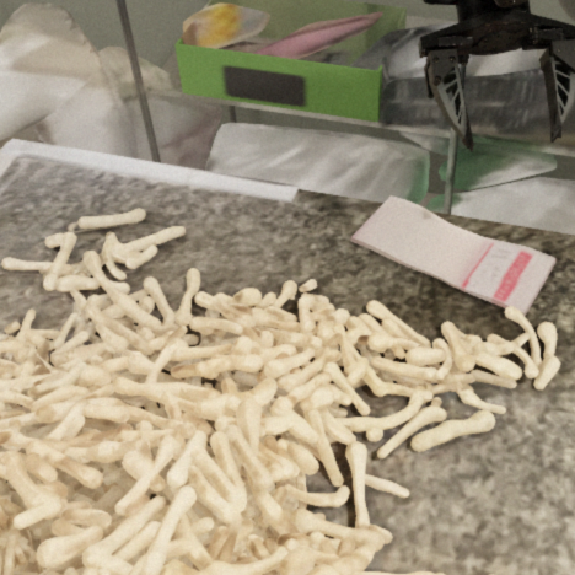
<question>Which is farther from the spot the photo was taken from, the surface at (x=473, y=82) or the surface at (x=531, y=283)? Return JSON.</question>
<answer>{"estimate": "surface at (x=473, y=82)"}</answer>
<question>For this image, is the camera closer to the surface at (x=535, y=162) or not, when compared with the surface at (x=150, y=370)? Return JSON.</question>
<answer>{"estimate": false}</answer>
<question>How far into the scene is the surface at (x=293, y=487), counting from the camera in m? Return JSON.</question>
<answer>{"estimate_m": 0.719}</answer>
